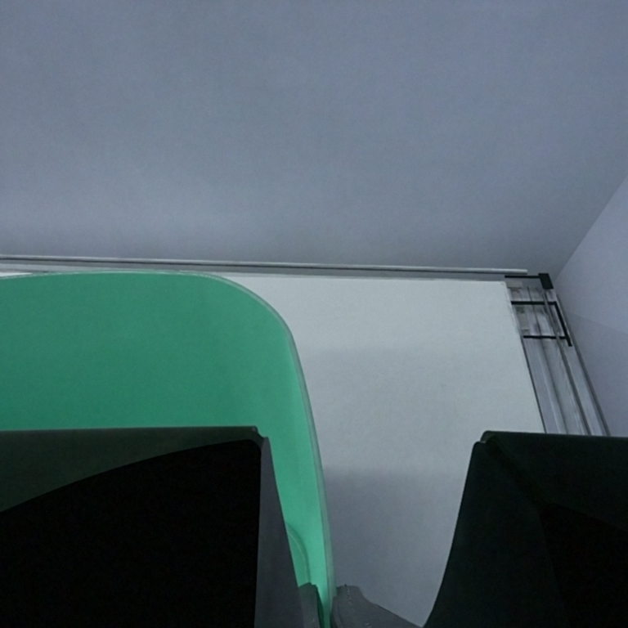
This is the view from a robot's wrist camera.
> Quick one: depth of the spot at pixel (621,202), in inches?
15.0 inches.
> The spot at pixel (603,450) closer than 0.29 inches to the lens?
No.
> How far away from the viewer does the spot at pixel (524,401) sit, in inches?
15.2 inches.
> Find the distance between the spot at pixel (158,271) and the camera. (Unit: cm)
15.0 centimetres.
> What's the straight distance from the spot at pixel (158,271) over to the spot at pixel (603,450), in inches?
5.9 inches.
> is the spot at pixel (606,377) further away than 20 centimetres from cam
Yes.
